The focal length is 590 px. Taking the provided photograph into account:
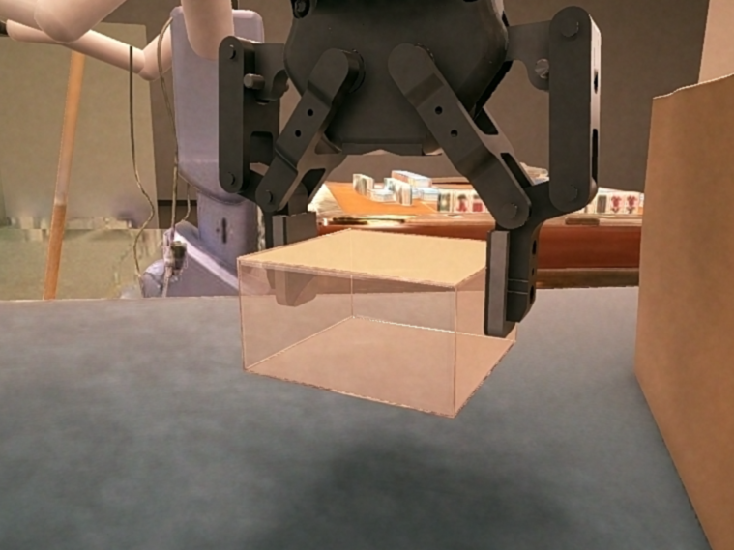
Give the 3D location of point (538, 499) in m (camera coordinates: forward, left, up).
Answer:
(0.219, -0.065, -0.084)

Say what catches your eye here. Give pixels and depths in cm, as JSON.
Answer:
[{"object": "clear plastic box", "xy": [310, 297], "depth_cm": 19.5}]

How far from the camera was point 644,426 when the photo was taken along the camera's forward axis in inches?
10.84

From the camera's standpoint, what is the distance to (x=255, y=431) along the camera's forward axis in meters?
0.27

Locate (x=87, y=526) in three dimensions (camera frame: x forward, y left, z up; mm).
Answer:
(203, 95, -86)

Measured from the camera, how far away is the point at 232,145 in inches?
9.16

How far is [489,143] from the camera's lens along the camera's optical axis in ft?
0.62

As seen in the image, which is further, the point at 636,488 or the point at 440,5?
the point at 636,488

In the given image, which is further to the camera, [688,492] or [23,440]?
[23,440]

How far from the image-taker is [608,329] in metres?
0.42

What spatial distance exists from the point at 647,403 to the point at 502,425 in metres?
0.09

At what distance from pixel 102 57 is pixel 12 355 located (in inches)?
59.17

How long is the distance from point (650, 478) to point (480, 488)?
0.07 m

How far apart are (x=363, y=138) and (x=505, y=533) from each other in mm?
145

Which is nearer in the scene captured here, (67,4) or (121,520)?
(121,520)

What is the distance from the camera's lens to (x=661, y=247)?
0.28 m

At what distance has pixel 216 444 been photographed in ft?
0.84

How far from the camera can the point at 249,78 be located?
22.3 cm
